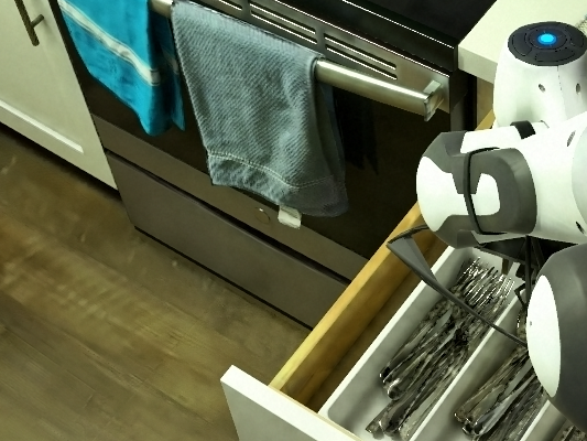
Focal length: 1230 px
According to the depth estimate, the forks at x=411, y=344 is 1.33 m from the camera.
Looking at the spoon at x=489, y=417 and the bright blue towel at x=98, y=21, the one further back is the bright blue towel.
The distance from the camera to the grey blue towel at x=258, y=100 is 1.60 m.
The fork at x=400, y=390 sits 1.30 m from the camera.
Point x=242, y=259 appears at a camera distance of 2.20 m.
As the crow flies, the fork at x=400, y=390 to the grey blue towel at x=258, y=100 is 0.48 m.
